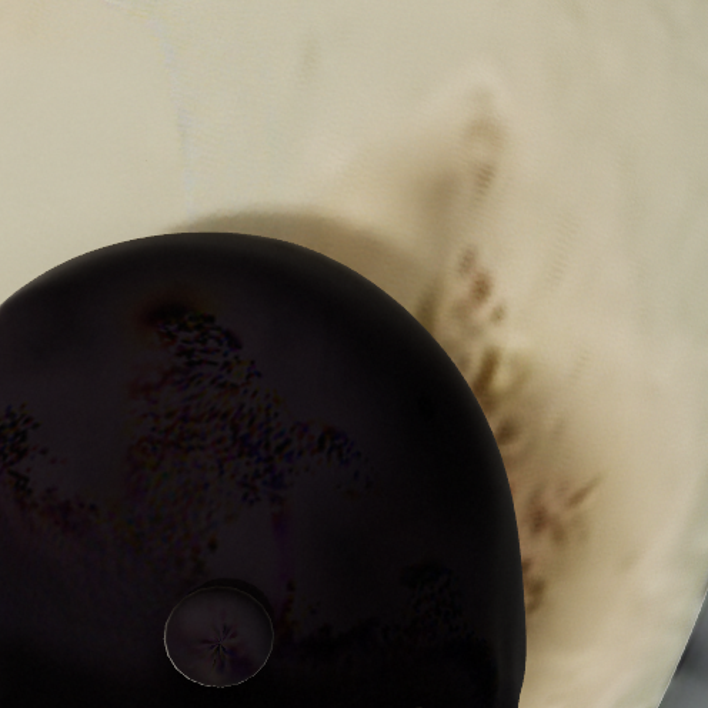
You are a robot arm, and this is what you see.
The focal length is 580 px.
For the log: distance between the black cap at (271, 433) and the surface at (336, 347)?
around 21 millimetres

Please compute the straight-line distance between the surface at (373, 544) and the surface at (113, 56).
around 194 millimetres

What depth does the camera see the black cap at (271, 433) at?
around 91 millimetres

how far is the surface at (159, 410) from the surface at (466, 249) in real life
around 151 millimetres

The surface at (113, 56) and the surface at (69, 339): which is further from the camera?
the surface at (113, 56)

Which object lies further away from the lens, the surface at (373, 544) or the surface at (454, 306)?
the surface at (454, 306)

